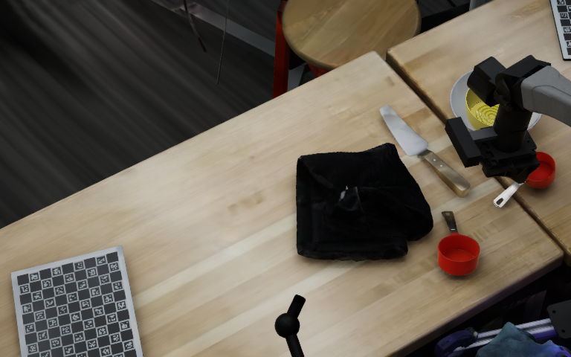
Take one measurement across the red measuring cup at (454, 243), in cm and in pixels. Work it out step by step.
Physical size ≈ 6.6 cm
Edge pixels: (439, 243), (477, 243)
Size in the image = 477 − 439 = 38 px
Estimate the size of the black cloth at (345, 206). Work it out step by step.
Physical size ≈ 23.2 cm
Edge pixels: (296, 214), (423, 196)
Size in the image = √((423 − 296)² + (214 − 196)²) = 128 px
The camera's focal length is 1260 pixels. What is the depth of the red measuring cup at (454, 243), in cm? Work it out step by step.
Distance from the camera = focal length × physical size ÷ size in the image = 1260 × 6.6 ÷ 38 = 218.8 cm
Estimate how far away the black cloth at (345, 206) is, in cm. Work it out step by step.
Distance from the camera = focal length × physical size ÷ size in the image = 1260 × 23.2 ÷ 128 = 228.4 cm
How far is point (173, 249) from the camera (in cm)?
227.3
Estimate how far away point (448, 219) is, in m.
2.282
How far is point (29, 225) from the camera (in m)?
2.311
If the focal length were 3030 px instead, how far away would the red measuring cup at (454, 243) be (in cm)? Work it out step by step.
Distance from the camera = focal length × physical size ÷ size in the image = 3030 × 6.6 ÷ 38 = 526.3 cm
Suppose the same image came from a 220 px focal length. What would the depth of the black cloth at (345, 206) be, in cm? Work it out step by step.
Distance from the camera = focal length × physical size ÷ size in the image = 220 × 23.2 ÷ 128 = 39.9 cm
